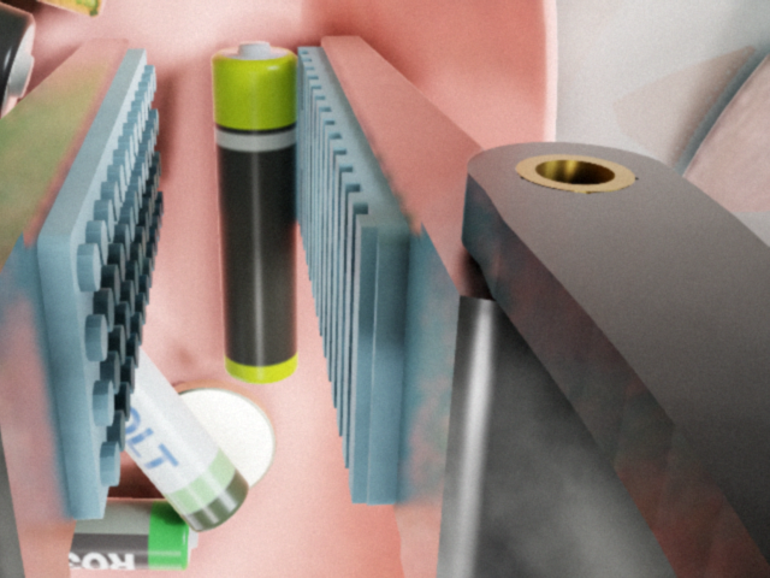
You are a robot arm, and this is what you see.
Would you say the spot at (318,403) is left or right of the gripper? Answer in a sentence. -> To line up with the spot at (318,403), the gripper must shift right.
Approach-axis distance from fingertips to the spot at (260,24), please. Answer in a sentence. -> The axial distance from the jaws to the spot at (260,24) is 0.6 centimeters.
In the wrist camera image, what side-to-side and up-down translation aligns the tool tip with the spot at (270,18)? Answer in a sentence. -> You point straight at the spot at (270,18) after moving 0.6 centimeters to the right and 1.3 centimeters up.
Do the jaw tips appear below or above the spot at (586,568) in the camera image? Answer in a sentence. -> In the camera image, the jaw tips are above the spot at (586,568).
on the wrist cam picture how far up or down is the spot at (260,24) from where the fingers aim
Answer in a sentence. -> The gripper's vertical error to the spot at (260,24), expressed in its own frame, is 1.3 centimeters up.
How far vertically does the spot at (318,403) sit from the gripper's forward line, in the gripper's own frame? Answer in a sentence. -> In the wrist view, the vertical jog that puts the tool tip in line with the spot at (318,403) is 4.2 centimeters down.
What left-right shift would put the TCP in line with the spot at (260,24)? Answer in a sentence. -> The arm's lateral step to align the jaws with the spot at (260,24) is 0.4 centimeters to the right.
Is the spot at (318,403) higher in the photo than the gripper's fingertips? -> No.
